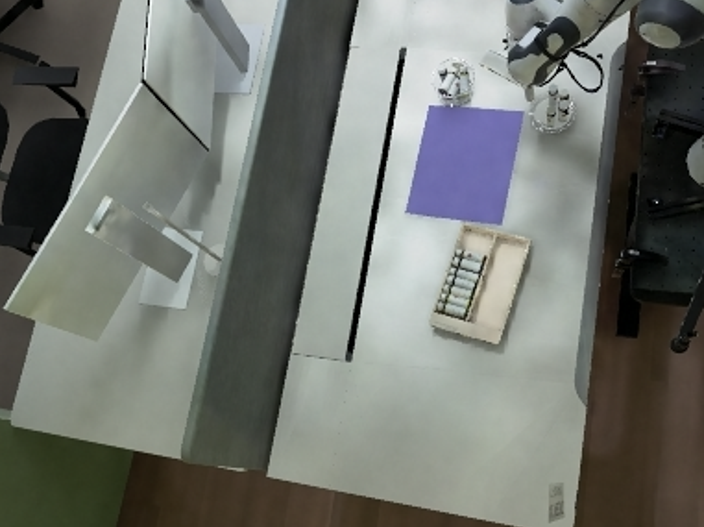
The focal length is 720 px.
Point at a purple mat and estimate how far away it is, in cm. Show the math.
Position in the image: (464, 156)
Edge pixels: (453, 219), (475, 107)
Size in pixels = √((475 − 453)² + (219 − 107)²) = 114 px
True size ≈ 32.6 cm
Distance = focal length × true size ÷ size in pixels = 720 × 32.6 ÷ 114 = 205.9 cm
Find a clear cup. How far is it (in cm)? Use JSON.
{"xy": [449, 63], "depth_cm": 195.8}
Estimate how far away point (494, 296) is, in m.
1.830
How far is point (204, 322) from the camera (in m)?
2.038
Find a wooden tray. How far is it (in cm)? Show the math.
Position in the image: (485, 326)
Edge pixels: (463, 334), (497, 231)
Size in pixels = √((497 − 463)² + (334 − 231)²) = 108 px
True size ≈ 28.3 cm
Distance = focal length × true size ÷ size in pixels = 720 × 28.3 ÷ 108 = 188.7 cm
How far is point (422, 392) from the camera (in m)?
1.824
